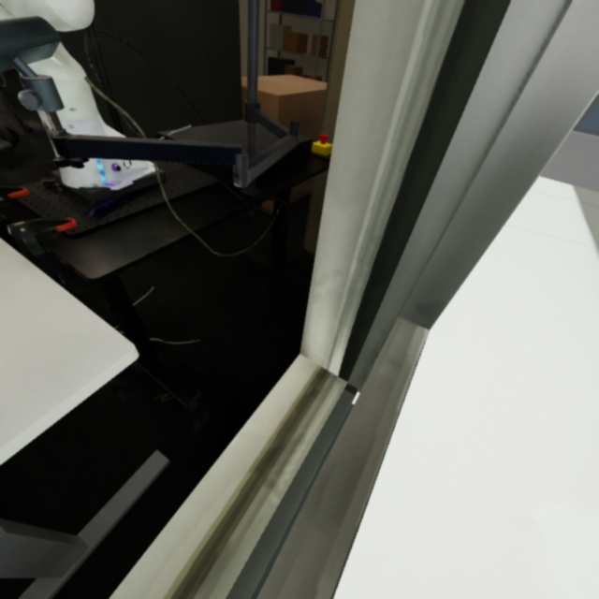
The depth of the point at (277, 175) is 100.2 cm.
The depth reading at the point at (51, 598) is 78.4 cm.
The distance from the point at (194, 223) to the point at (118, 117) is 58.0 cm.
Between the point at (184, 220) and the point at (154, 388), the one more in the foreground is the point at (184, 220).
